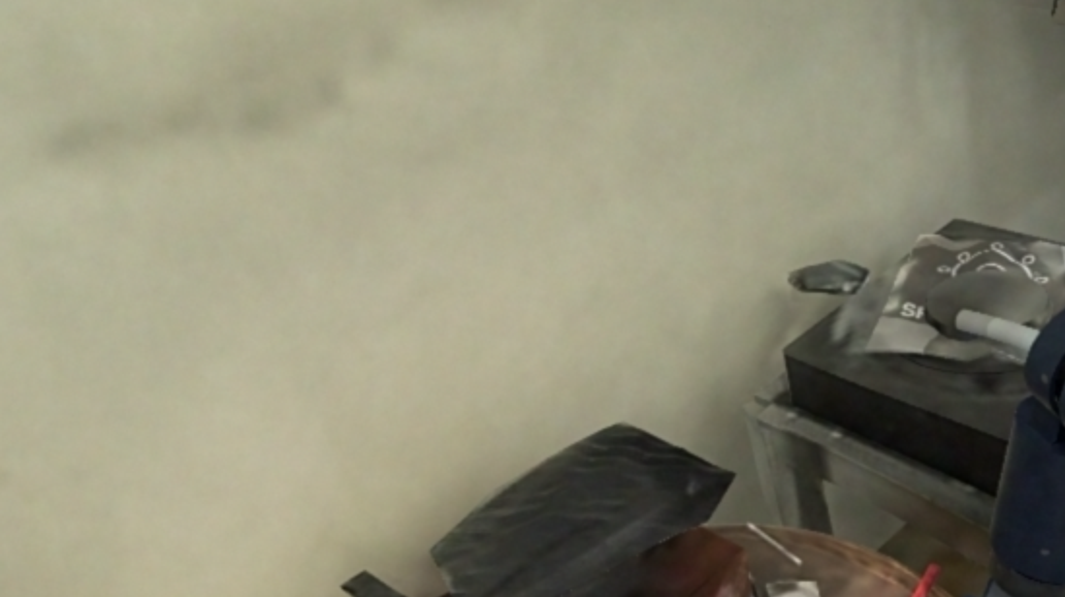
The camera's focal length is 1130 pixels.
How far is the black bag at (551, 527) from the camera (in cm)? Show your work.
Real size ≈ 23.1 cm
Opposite edges: (446, 581), (694, 455)
Size in the image = √((694 - 446)² + (581 - 455)²) = 278 px
Distance from the camera = focal length × real size / size in the image = 1130 × 23.1 / 278 = 93.9 cm
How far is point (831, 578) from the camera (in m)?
1.038
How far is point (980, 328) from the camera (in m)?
1.053
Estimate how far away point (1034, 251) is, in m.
1.172
